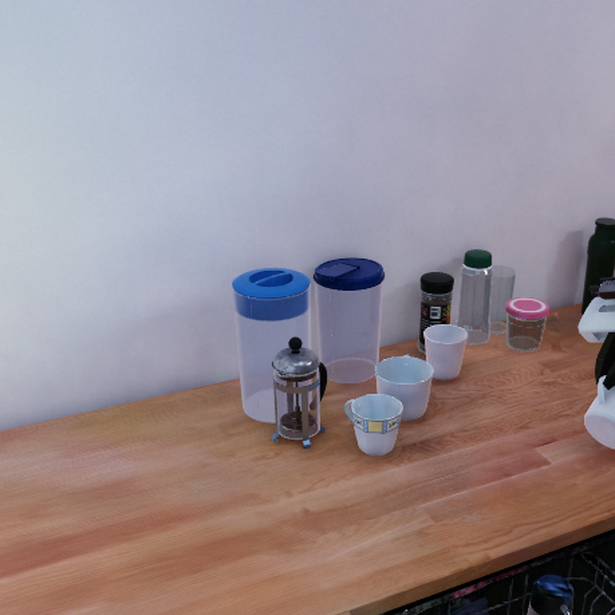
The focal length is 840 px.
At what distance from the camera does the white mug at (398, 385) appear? 4.6 feet.
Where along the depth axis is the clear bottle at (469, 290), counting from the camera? 5.5 feet.
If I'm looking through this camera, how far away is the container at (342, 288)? 4.9 feet.
